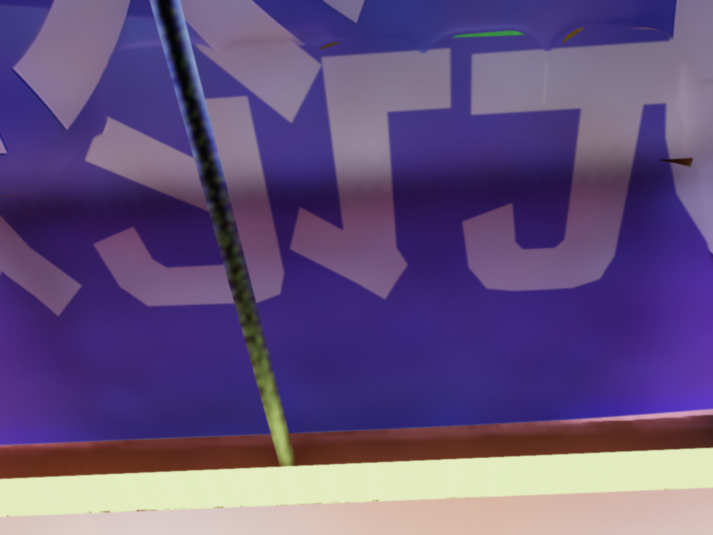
please estimate depth for the surface at (28,455)
Roughly is fine.
It's about 1.9 m away.
please estimate depth for the surface at (664,428)
Roughly is fine.
It's about 1.8 m away.
please estimate depth for the surface at (199,90)
Roughly is fine.
It's about 1.1 m away.
please estimate depth for the surface at (512,454)
Roughly is fine.
It's about 1.8 m away.
please estimate depth for the surface at (144,446)
Roughly is fine.
It's about 1.9 m away.
please estimate depth for the surface at (271,440)
Roughly is fine.
It's about 1.9 m away.
From the camera, how far is the surface at (108,447)? Roughly is fine.
The depth is 1.9 m.
Estimate, in the real 3D scene, the distance from the surface at (271,440) to the surface at (108,447). Roughly is fine.
roughly 0.4 m
